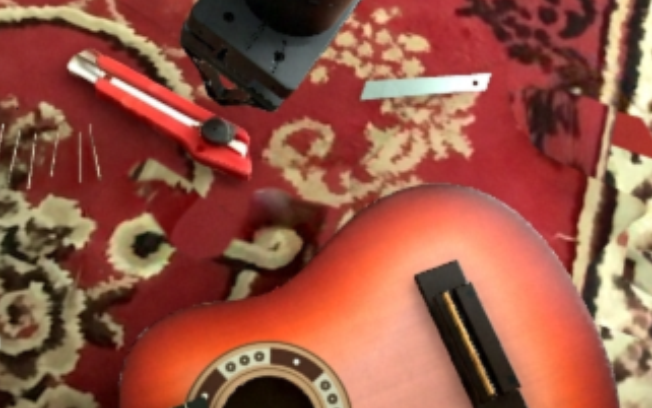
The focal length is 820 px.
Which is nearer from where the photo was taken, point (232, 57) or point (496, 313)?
point (232, 57)

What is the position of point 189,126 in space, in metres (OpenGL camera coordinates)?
(-0.091, 0.051, -0.555)

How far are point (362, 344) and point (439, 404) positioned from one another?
0.053 meters

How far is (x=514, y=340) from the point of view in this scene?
454 millimetres

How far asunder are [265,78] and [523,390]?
21.8 centimetres

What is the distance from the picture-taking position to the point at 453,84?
60.3 centimetres

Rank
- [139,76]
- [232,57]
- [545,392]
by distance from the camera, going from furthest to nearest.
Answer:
[139,76]
[545,392]
[232,57]

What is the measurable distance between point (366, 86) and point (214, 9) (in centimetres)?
20.3

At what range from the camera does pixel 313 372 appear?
17.11 inches

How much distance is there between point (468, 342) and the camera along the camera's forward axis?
438 millimetres

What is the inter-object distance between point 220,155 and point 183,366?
167 mm

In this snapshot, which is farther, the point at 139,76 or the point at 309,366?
the point at 139,76

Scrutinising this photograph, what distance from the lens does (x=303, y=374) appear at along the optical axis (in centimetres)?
43.4

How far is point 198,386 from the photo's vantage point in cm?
42.6

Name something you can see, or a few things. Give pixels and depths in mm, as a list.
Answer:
- red utility knife (206, 149): 550 mm
- flat metal strip (441, 84): 601 mm
- small orange red guitar (435, 313): 452 mm

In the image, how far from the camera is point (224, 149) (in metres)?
0.551

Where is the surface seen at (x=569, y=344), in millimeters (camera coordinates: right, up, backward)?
(138, -79, -456)

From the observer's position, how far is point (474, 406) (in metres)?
0.433
